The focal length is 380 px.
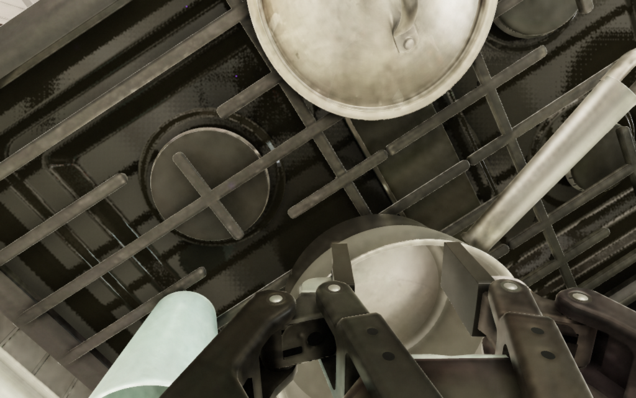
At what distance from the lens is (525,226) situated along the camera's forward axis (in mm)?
449

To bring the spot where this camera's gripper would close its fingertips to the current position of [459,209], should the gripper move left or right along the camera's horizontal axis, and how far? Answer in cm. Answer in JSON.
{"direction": "right", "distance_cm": 11.3}

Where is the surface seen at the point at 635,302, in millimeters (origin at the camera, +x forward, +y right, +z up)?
(445, 369, -120)

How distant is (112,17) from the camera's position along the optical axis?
0.298m

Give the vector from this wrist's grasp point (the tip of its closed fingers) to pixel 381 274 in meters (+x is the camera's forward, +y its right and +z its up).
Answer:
(0.191, 0.026, -0.043)

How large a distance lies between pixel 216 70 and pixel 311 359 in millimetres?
295

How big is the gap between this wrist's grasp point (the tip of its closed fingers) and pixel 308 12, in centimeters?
20.1

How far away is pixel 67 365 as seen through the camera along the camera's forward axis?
340 millimetres

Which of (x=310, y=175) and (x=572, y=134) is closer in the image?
(x=572, y=134)

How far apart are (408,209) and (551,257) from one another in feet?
0.535

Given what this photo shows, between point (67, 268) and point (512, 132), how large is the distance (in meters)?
0.423

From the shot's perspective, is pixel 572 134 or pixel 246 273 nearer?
pixel 572 134

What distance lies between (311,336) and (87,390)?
469mm

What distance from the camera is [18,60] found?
0.876 ft

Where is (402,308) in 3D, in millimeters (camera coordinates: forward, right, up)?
(377, 83, -107)

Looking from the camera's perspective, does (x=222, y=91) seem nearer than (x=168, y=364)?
No

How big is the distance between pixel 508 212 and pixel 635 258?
0.267 meters

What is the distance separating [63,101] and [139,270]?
0.165m

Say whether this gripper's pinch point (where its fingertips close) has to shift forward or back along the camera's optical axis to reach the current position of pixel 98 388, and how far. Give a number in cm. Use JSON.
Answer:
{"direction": "forward", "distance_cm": 5.1}

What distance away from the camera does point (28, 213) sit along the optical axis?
0.330 m

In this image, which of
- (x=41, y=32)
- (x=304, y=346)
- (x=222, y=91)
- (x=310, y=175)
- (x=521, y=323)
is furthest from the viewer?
(x=310, y=175)

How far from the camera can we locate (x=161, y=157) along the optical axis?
0.333 meters

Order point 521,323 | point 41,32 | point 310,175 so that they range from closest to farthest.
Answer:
point 521,323 → point 41,32 → point 310,175

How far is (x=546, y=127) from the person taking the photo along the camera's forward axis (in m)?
0.412

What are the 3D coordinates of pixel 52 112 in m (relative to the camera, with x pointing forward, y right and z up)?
(0.319, -0.222, 0.072)

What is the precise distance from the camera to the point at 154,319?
0.947ft

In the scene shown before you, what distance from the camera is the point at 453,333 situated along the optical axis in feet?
1.194
